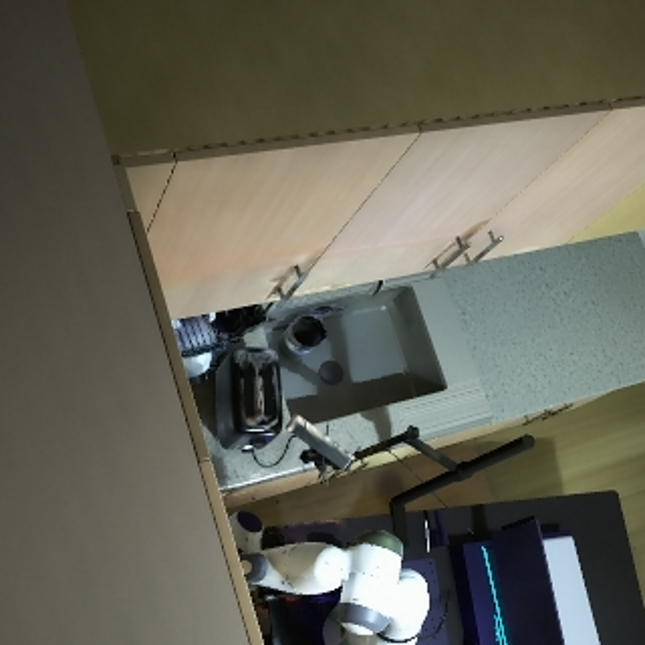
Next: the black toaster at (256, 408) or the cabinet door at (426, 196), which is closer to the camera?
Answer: It's the cabinet door.
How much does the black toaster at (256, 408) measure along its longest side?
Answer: It measures roughly 0.30 m.
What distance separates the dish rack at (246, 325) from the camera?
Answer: The depth is 2.44 m.
